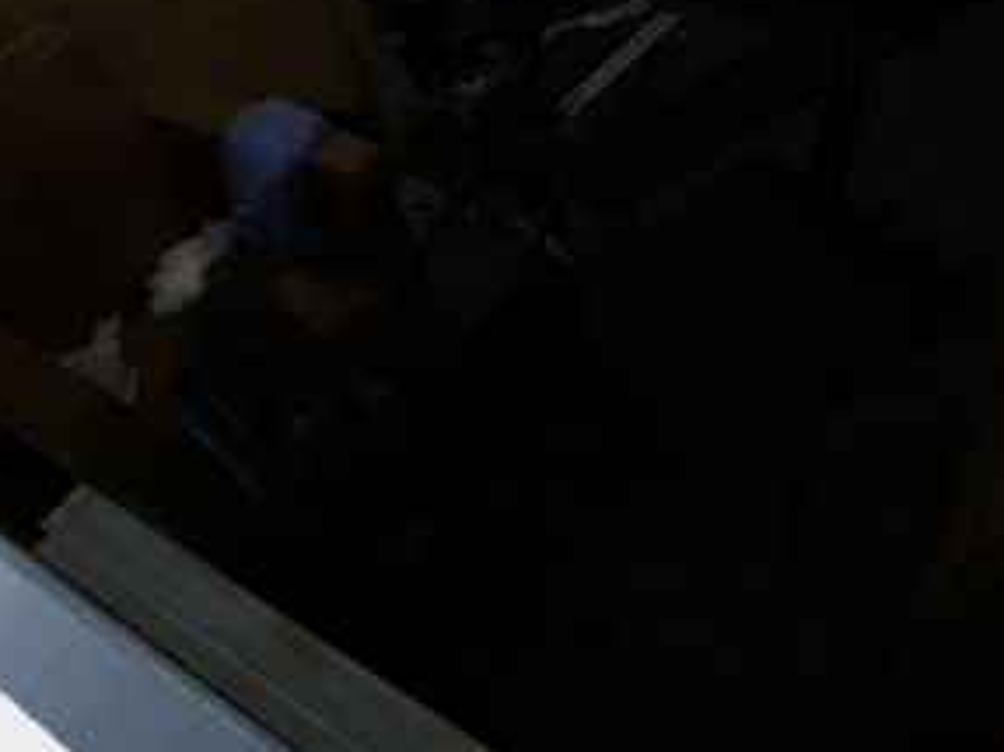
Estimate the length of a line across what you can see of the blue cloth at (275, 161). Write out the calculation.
Real span ≈ 28.7 cm
Opposite edges: (263, 248), (284, 102)
Span in pixels = sqrt((284 - 263)^2 + (248 - 102)^2) = 148 px
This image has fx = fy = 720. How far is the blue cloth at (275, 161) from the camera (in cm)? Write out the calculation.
Distance = focal length * real span / span in pixels = 720 * 28.7 / 148 = 139.6 cm
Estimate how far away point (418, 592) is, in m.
1.61
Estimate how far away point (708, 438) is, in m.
1.72
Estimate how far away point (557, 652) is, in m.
1.50
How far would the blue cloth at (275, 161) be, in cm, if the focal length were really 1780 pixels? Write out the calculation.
Distance = focal length * real span / span in pixels = 1780 * 28.7 / 148 = 345.2 cm
